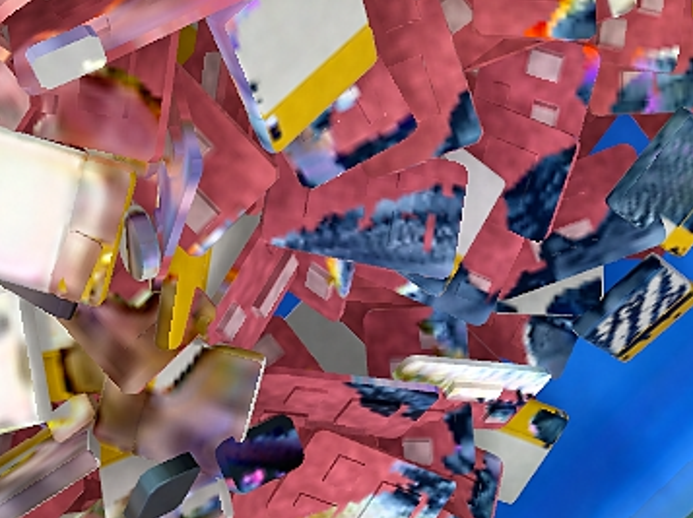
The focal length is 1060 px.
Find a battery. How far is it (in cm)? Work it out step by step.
Position in the image: (18, 241)
Endpoints: (16, 284), (56, 143)
Span in the image = sqrt((56 - 16)^2 + (284 - 143)^2) = 147 px
Actual span: about 1.9 cm
Distance from the camera = focal length * actual span / span in the image = 1060 * 1.9 / 147 = 13.7 cm
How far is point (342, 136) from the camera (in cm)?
13.1
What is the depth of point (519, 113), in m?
0.157
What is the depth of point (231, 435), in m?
0.145
